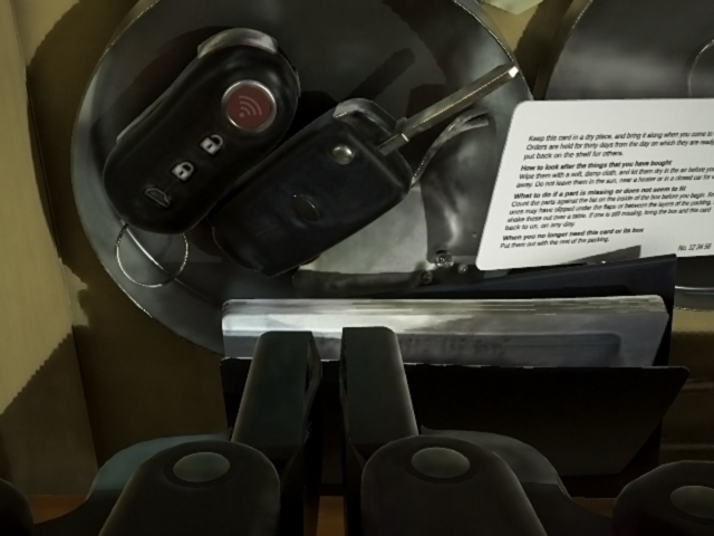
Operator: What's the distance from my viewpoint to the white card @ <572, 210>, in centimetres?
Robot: 26.0
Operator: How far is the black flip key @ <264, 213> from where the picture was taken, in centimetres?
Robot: 26.1
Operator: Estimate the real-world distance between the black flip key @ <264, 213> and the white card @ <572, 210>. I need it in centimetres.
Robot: 8.7
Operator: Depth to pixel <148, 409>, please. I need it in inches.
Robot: 12.9
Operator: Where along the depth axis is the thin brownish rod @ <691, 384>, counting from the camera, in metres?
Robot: 0.319
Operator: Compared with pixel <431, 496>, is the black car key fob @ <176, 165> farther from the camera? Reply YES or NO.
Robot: YES
